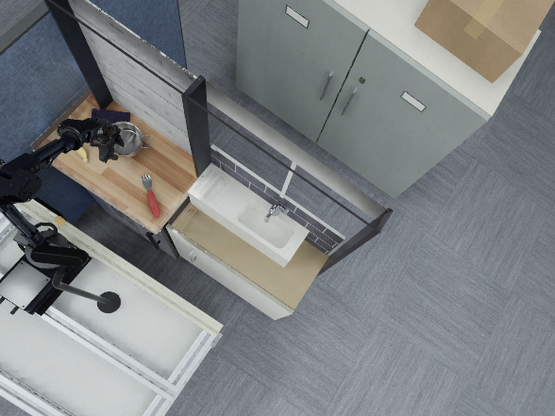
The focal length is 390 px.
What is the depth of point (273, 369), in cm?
160.8
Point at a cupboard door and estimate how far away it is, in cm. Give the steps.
Location: (236, 286)
Endpoints: (171, 237), (285, 316)
Apparent size = √((285 − 171)² + (316 − 237)²) = 139 px
Real size ≈ 47.1 cm
Depth = focal length × real size ÷ apparent size = 390 × 47.1 ÷ 139 = 132.2 cm
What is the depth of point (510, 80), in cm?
121.9
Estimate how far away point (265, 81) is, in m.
1.625
